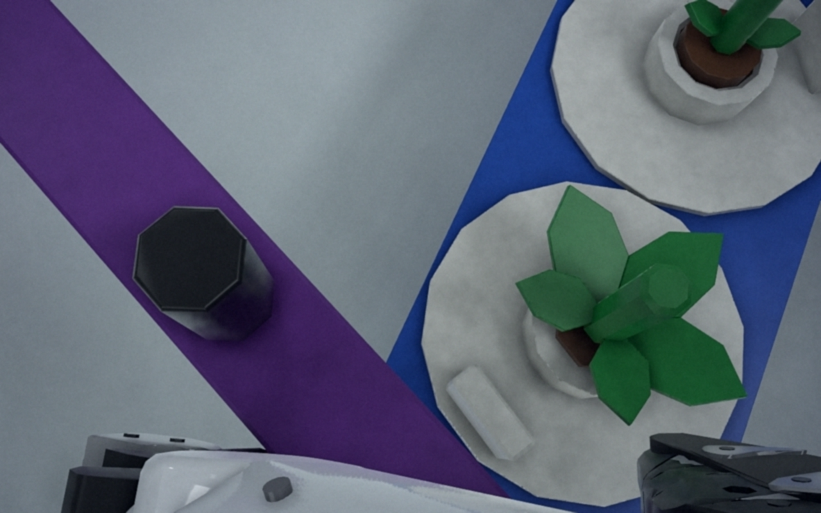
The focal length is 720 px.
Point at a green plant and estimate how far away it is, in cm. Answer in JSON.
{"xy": [619, 290], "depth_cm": 18.3}
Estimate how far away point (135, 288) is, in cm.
13.3
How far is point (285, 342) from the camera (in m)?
0.132
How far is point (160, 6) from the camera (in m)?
0.410
